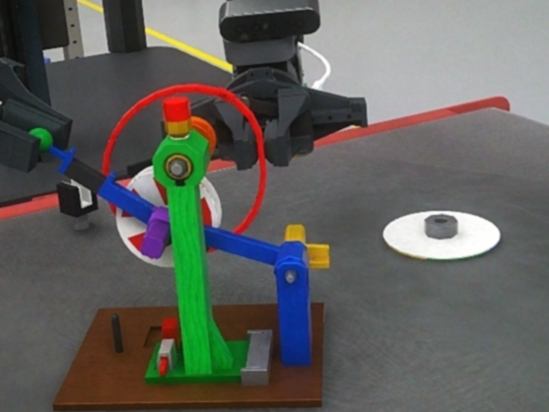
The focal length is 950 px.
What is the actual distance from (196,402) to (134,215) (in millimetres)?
133

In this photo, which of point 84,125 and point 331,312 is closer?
point 331,312

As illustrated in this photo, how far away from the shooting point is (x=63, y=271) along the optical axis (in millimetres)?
846

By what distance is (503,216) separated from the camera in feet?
2.957

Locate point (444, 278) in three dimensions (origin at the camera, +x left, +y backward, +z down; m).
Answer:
(-0.140, -0.790, 0.060)

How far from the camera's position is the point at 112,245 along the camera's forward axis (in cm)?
89.1

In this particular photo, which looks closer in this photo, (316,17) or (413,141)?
(316,17)

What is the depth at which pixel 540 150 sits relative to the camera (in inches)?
41.91

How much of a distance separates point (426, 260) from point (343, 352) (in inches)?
6.54

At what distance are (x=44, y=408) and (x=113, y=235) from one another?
29.1 cm

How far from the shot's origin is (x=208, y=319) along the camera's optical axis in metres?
0.642

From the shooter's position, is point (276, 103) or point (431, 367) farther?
point (276, 103)

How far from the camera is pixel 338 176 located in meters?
1.025

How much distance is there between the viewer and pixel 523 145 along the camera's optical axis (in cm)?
108.3

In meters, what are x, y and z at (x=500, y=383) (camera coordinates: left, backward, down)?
(-0.151, -0.640, 0.119)

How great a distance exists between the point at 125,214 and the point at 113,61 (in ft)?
3.632

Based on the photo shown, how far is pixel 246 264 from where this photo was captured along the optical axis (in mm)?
837
